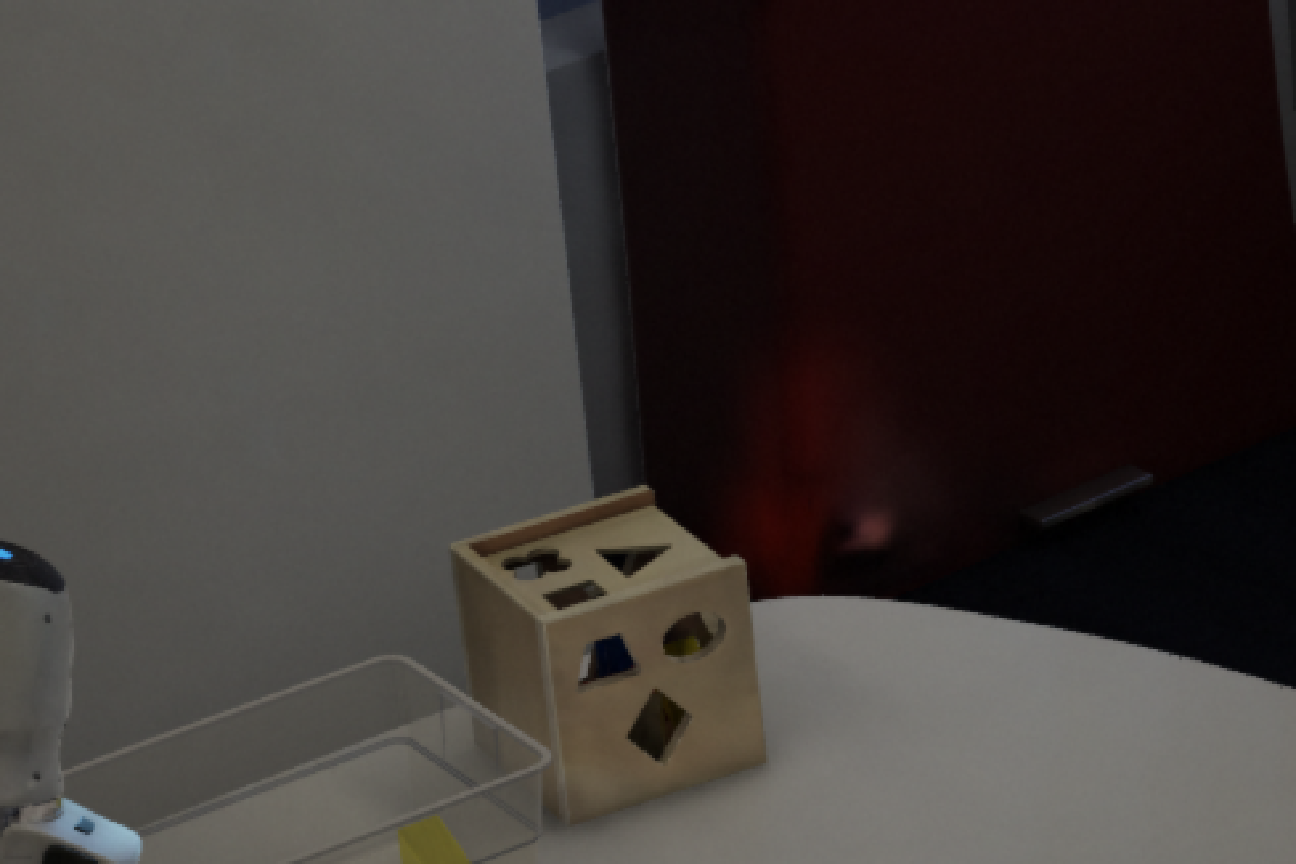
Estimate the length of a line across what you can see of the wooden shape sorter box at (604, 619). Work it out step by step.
Real size ≈ 19.9 cm
Edge pixels: (570, 506), (658, 797)
Apparent size = sqrt((658 - 570)^2 + (797 - 506)^2) = 304 px
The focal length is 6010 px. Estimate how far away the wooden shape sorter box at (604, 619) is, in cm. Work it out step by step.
Depth = focal length * real size / apparent size = 6010 * 19.9 / 304 = 393.4 cm
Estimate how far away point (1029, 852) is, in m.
3.626
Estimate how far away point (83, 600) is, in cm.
500.6
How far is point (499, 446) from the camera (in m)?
5.206
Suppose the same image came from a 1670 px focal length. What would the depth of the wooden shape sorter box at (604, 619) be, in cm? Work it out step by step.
Depth = focal length * real size / apparent size = 1670 * 19.9 / 304 = 109.3 cm
